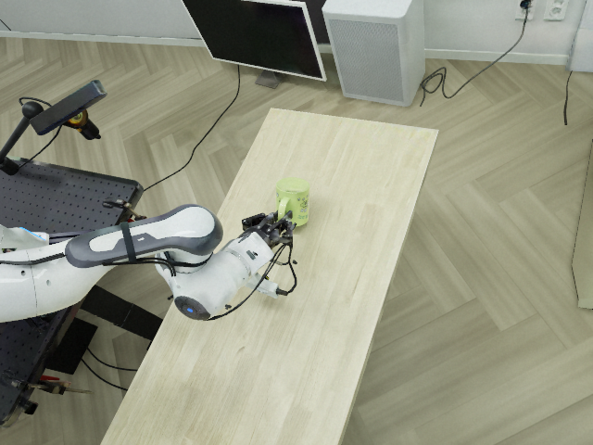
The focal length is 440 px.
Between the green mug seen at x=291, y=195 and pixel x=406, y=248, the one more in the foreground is the green mug seen at x=291, y=195.
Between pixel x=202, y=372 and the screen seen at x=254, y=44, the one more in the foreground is pixel x=202, y=372.
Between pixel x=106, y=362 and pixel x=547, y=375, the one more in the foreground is pixel x=547, y=375.
